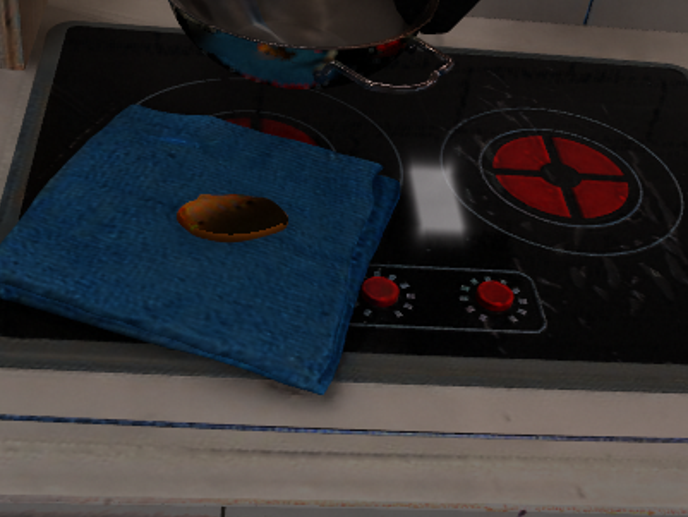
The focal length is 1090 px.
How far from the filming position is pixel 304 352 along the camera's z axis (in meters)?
0.31

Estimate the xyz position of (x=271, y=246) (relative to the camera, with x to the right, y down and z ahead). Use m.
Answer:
(-0.023, -0.004, 0.344)

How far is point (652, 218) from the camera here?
0.40 meters

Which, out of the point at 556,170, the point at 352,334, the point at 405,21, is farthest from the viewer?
the point at 556,170

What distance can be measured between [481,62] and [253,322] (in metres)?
0.20

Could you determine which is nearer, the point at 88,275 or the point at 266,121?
the point at 88,275

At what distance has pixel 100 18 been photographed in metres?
0.47

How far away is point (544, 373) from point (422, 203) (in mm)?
85

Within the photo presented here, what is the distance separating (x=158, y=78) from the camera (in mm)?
427

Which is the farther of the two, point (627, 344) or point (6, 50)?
point (6, 50)

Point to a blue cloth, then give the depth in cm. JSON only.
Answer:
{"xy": [112, 191], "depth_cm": 35.9}

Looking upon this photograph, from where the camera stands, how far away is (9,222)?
1.147 feet

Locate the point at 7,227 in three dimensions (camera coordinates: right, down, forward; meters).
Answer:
(-0.107, -0.010, 0.348)

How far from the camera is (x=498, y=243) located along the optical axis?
373 mm

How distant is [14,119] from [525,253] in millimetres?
192

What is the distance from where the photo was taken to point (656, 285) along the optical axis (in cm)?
36.6

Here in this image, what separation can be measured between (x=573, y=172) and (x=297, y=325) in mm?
145

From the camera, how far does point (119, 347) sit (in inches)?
12.34
